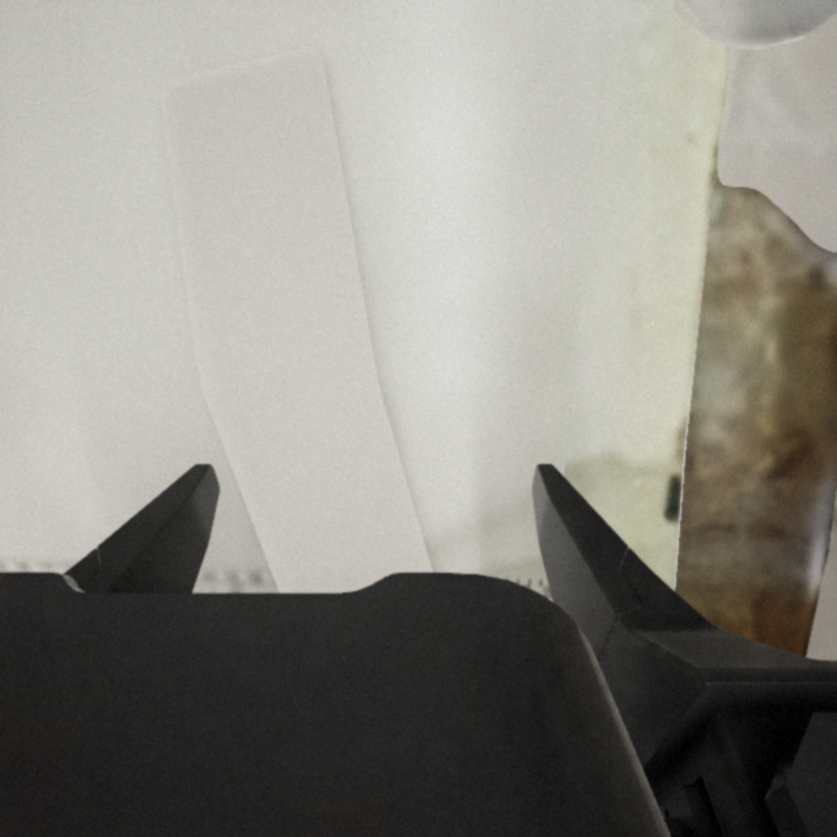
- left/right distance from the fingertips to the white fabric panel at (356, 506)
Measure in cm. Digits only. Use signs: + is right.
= -1.5
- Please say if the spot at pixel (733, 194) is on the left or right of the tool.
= right
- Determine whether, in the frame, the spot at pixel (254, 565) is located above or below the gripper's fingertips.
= below
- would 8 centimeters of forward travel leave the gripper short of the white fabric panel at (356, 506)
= no
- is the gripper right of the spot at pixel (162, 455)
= yes
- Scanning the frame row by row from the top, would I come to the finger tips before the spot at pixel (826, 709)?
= yes
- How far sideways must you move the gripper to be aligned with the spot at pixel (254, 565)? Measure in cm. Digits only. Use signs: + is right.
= -6.1
